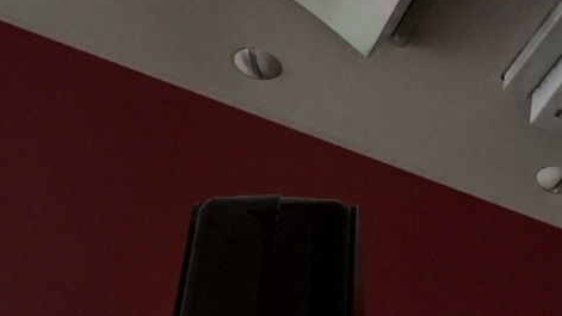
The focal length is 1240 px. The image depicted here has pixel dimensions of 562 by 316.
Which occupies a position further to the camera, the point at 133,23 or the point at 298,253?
the point at 133,23

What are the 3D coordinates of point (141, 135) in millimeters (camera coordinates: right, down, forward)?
(-23, -4, 206)

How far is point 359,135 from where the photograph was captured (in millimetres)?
176

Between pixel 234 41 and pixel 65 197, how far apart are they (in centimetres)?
7.6

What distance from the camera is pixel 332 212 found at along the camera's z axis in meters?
0.102

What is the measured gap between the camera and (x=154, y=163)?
212 millimetres

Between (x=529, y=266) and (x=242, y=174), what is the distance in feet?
0.167

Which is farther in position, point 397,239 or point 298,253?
point 397,239

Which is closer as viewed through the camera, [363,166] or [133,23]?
[133,23]

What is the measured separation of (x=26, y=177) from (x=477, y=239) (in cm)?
8.2

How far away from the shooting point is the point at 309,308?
0.093 m

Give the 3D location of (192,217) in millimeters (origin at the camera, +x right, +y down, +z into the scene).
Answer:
(-7, 5, 103)

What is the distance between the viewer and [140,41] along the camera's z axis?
0.171m

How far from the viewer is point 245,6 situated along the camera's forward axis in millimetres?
159

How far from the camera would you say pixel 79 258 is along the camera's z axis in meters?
0.249

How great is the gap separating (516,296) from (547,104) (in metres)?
0.075

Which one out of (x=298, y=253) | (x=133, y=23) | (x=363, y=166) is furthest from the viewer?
(x=363, y=166)

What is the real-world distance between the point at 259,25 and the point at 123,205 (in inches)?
2.93

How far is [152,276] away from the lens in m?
0.247

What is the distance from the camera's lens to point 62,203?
0.760ft

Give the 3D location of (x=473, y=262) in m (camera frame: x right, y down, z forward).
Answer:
(0.033, 0.018, 0.212)

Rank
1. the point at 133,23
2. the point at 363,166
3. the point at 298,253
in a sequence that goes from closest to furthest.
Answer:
the point at 298,253 < the point at 133,23 < the point at 363,166

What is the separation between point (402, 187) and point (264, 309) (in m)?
0.107
